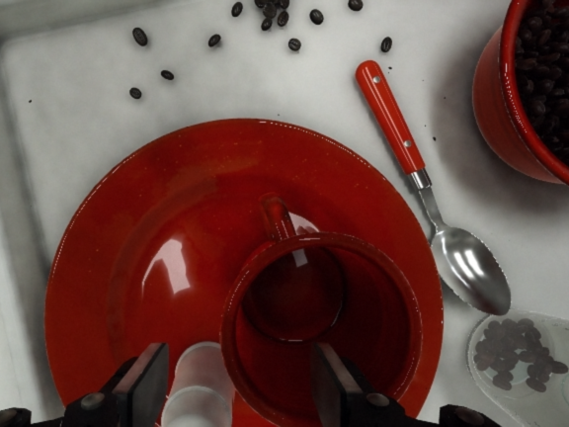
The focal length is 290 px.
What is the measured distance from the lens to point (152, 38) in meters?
0.203

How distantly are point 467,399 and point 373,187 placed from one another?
0.571ft

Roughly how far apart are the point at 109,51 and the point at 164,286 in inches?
6.85

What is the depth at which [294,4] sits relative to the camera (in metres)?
0.219

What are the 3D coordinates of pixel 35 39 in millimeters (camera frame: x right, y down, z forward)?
(-180, -126, 190)

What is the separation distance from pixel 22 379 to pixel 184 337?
0.328 ft

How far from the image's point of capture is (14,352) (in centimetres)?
16.3

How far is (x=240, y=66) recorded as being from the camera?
0.696 ft

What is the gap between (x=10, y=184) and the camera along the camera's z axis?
177mm

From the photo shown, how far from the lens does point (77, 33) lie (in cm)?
19.5

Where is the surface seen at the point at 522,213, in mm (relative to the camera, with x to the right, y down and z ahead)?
(173, 0, 242)

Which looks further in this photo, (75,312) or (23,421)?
(75,312)

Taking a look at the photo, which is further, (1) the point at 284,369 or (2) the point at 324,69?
(2) the point at 324,69

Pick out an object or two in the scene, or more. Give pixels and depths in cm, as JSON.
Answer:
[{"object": "red bowl", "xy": [504, 116], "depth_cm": 19.9}, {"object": "metal spoon", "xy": [481, 273], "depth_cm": 22.6}, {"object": "small shaker bottle", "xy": [195, 371], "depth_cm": 16.9}]

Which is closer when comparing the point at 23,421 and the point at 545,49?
the point at 23,421

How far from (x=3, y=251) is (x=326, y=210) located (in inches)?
8.36

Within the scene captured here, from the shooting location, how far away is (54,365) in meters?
0.169

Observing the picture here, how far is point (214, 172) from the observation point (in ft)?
0.641
